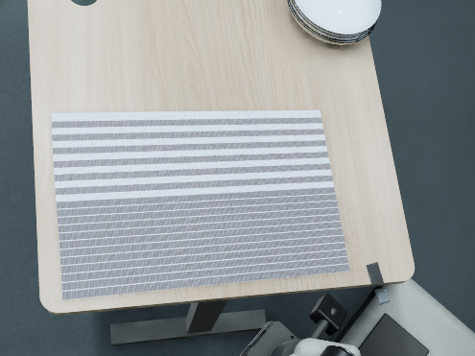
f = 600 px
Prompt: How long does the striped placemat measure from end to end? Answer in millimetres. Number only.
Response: 444

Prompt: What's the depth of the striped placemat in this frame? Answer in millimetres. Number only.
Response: 964

